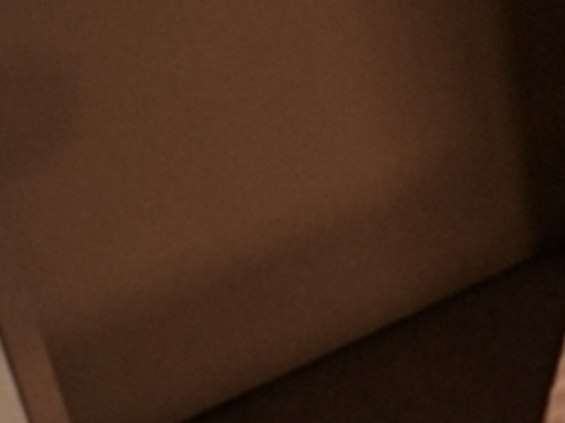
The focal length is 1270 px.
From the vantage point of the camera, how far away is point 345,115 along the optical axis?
43.7 cm

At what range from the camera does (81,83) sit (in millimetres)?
388

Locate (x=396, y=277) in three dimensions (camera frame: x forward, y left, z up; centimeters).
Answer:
(47.3, -4.2, -2.4)

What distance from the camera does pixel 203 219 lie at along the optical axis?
42.6cm

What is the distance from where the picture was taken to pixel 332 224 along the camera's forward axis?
45.1cm

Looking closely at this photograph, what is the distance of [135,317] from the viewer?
42.7cm

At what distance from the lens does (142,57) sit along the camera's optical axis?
15.54 inches

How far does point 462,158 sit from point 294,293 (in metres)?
0.080

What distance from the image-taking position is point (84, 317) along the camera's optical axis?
0.418m

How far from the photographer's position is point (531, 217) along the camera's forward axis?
1.619 feet

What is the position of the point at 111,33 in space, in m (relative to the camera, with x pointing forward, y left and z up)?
(0.387, 0.053, 0.055)

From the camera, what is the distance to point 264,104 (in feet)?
1.382

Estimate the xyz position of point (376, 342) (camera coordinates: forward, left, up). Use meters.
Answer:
(0.471, -0.035, -0.048)

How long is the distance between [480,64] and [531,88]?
0.027 meters
